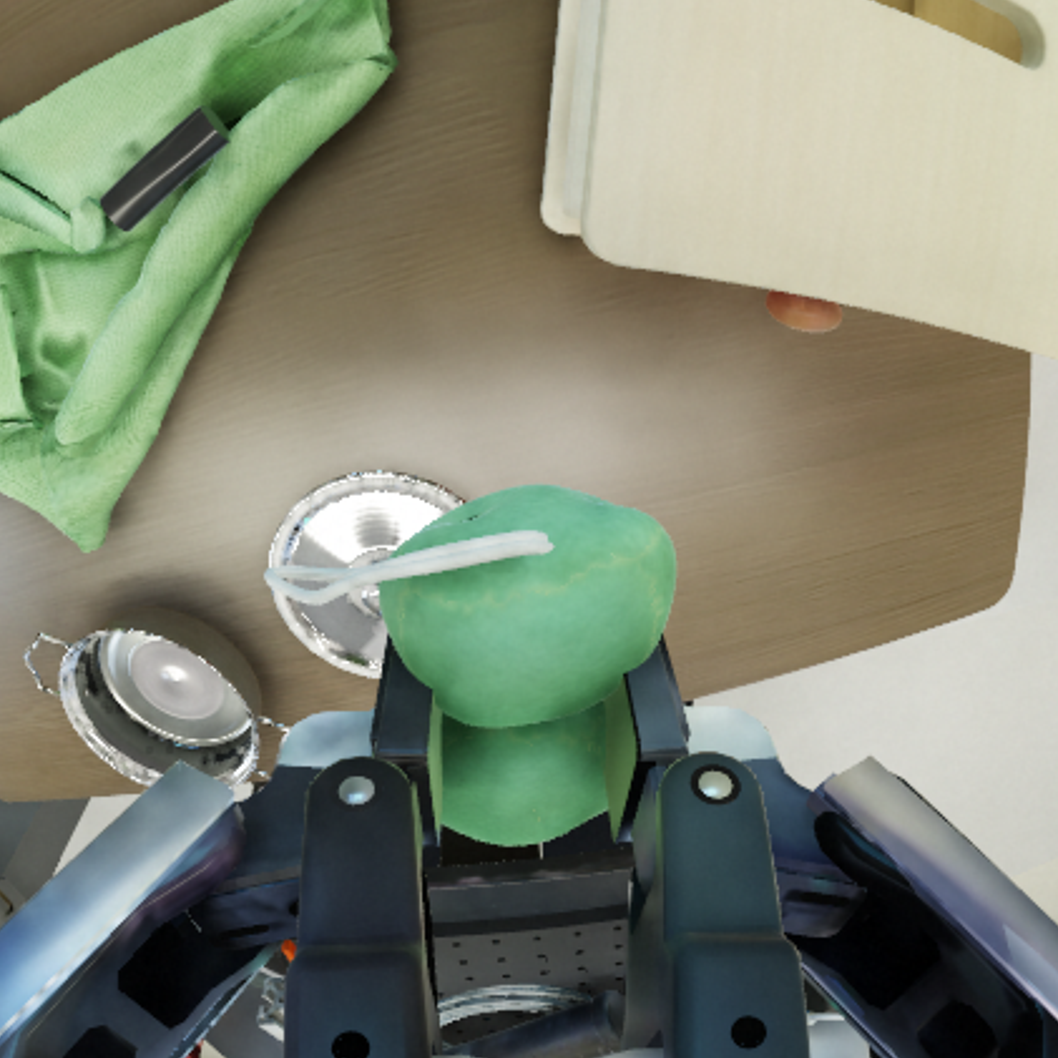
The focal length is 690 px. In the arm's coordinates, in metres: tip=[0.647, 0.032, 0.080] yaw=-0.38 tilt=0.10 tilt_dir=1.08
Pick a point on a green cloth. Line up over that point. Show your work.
Green cloth: pixel (119, 219)
Spot straight below the gripper: (501, 392)
Offset right in the image ≈ -0.123 m
Offset up in the image ≈ 0.071 m
Image right, in the arm's axes = (cos(yaw), sin(yaw)) = (cos(-0.38), sin(-0.38)) = (0.929, -0.371)
Image up, in the arm's axes = (-sin(yaw), cos(yaw)) = (0.371, 0.929)
Move = offset right × image right + offset up × image up = -0.123 × (0.929, -0.371) + 0.071 × (0.371, 0.929) = (-0.088, 0.112) m
New position = tip + move = (0.647, 0.032) + (-0.088, 0.112) = (0.559, 0.144) m
Distance to move = √((-0.088)² + 0.112²) = 0.142 m
Lined up already (within 0.02 m)? 0.142 ≥ 0.02, so no
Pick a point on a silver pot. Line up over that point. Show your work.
Silver pot: pixel (207, 699)
Spot straight below the gripper: (501, 392)
Offset right in the image ≈ -0.140 m
Offset up in the image ≈ -0.145 m
Image right, in the arm's axes = (cos(yaw), sin(yaw)) = (cos(-0.38), sin(-0.38)) = (0.929, -0.371)
Image up, in the arm's axes = (-sin(yaw), cos(yaw)) = (0.371, 0.929)
Move = offset right × image right + offset up × image up = -0.140 × (0.929, -0.371) + (-0.145) × (0.371, 0.929) = (-0.184, -0.083) m
New position = tip + move = (0.647, 0.032) + (-0.184, -0.083) = (0.463, -0.051) m
Distance to move = √((-0.184)² + (-0.083)²) = 0.202 m
Lined up already (within 0.02 m)? 0.202 ≥ 0.02, so no
